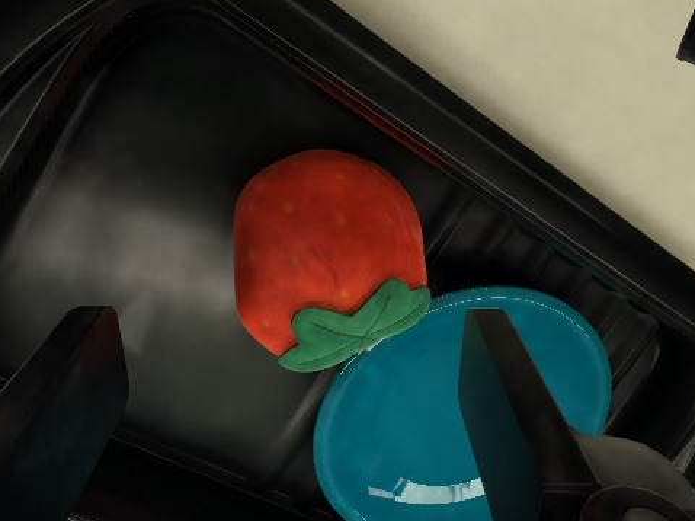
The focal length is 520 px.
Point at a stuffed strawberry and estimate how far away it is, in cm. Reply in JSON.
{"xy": [316, 301], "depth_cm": 11.3}
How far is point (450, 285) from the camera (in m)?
0.164
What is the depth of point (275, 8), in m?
0.109
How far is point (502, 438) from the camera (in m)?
0.072
